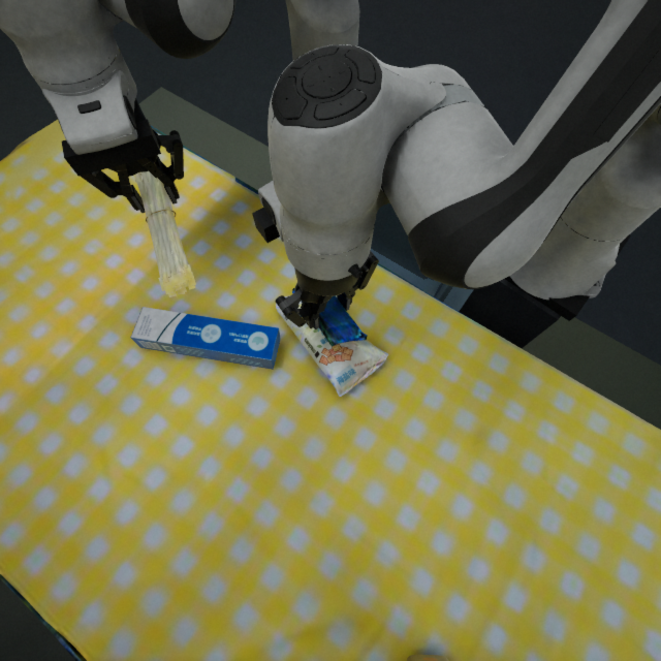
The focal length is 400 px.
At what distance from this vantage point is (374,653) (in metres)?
0.485

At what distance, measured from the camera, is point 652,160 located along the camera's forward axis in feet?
1.490

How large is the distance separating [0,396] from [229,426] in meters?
0.356

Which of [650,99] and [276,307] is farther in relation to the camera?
[276,307]

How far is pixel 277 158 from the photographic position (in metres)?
0.275

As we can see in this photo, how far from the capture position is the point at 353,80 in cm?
24.4

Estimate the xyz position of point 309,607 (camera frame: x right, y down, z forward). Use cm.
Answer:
(-2.7, 34.9, 50.3)

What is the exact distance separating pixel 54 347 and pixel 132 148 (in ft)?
1.260

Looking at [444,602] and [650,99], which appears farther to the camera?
[444,602]

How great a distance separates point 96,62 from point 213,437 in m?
0.462

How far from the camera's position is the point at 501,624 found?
19.55 inches

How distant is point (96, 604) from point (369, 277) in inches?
21.23

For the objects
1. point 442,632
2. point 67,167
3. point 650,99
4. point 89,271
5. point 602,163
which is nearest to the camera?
point 650,99

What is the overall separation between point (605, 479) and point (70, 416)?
78.0cm

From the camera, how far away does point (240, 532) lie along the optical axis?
536 millimetres

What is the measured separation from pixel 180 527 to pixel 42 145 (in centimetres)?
79.2

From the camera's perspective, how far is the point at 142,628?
0.494 m

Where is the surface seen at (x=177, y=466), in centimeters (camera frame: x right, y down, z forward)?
(-21.8, 19.3, 56.8)

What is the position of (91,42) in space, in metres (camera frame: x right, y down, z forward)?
(-0.222, -0.267, 0.371)

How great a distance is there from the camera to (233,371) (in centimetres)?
62.3

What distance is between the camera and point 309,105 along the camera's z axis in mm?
243

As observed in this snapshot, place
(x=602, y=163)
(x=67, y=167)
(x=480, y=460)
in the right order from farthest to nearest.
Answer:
(x=67, y=167)
(x=480, y=460)
(x=602, y=163)

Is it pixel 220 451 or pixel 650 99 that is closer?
pixel 650 99
